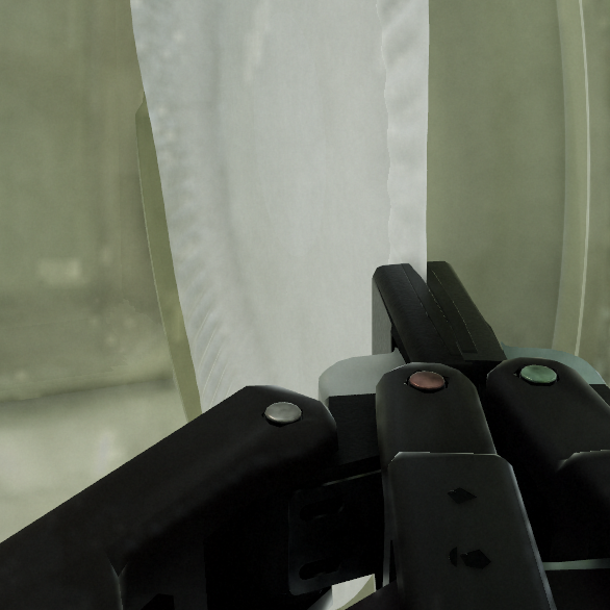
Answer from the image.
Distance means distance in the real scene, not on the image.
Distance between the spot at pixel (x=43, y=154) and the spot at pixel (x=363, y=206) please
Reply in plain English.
The Euclidean distance from the spot at pixel (x=43, y=154) to the spot at pixel (x=363, y=206) measures 246 millimetres.
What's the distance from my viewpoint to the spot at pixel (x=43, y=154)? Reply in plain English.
The range from the camera to the spot at pixel (x=43, y=154) is 428 millimetres.
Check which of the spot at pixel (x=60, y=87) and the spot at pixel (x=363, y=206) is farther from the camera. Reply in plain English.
Between the spot at pixel (x=60, y=87) and the spot at pixel (x=363, y=206), the greater distance from the camera belongs to the spot at pixel (x=60, y=87).
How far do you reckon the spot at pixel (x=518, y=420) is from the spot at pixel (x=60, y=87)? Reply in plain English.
A string stretched from the spot at pixel (x=518, y=420) to the spot at pixel (x=60, y=87) would measure 338 millimetres.
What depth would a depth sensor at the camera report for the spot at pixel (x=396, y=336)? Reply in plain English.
From where the picture was taken, the spot at pixel (x=396, y=336) is about 148 millimetres away.
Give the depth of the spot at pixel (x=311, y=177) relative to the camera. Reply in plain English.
Seen from the camera, the spot at pixel (x=311, y=177) lies at a depth of 248 millimetres.
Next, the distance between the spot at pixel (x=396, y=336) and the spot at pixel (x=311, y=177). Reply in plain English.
Measured in 3D, the distance from the spot at pixel (x=396, y=336) to the spot at pixel (x=311, y=177) is 106 millimetres.
